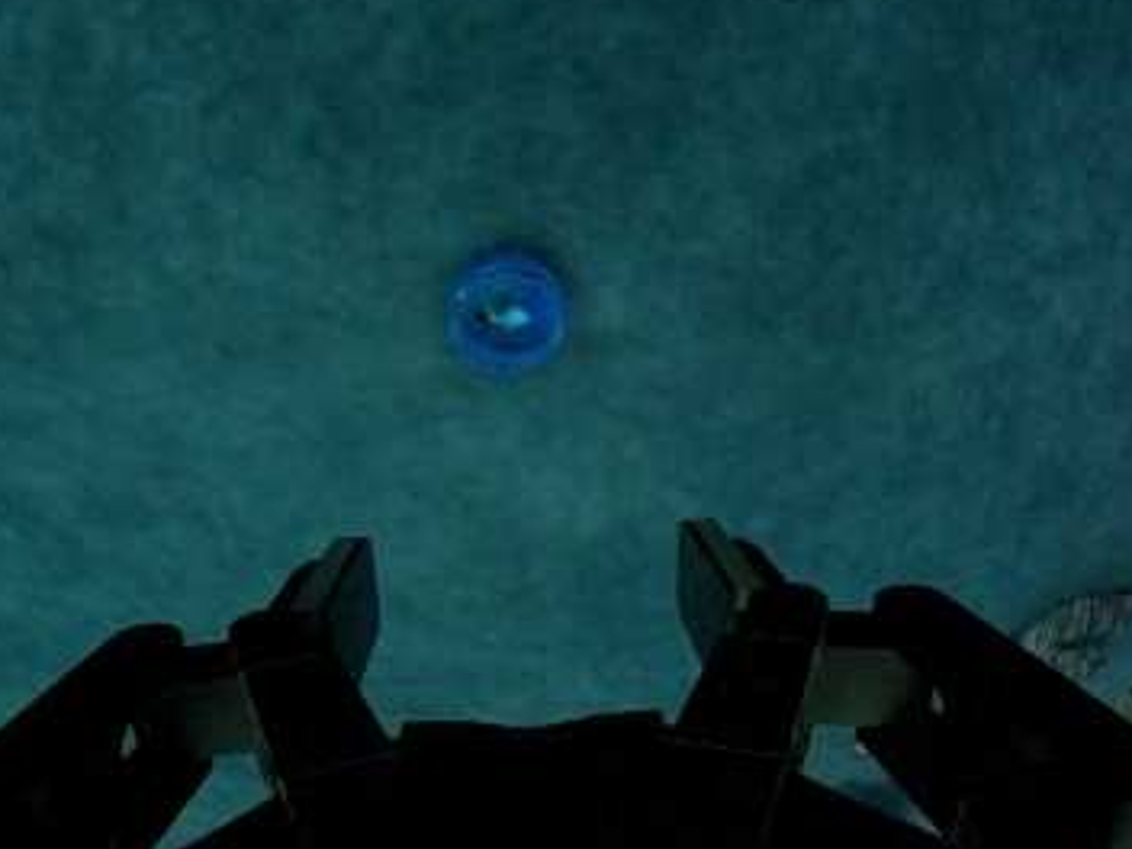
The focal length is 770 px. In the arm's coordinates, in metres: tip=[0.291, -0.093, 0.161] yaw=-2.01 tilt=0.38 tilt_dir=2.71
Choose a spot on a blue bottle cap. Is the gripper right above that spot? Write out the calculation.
Blue bottle cap: at (503, 329)
Where the gripper would land: (515, 374)
Error right in the picture ≈ -0.003 m
Error up in the picture ≈ 0.015 m
Picture right, in the arm's axes = (cos(yaw), sin(yaw)) = (cos(-2.01), sin(-2.01)) = (-0.425, -0.905)
Picture up, in the arm's axes = (-sin(yaw), cos(yaw)) = (0.905, -0.425)
Move = error right × picture right + error up × picture up = -0.003 × (-0.425, -0.905) + 0.015 × (0.905, -0.425) = (0.015, -0.004) m
New position = tip + move = (0.291, -0.093) + (0.015, -0.004) = (0.306, -0.097) m
Distance to move = √(0.015² + (-0.004)²) = 0.016 m
Lined up (within 0.02 m)? 0.016 < 0.02, so yes
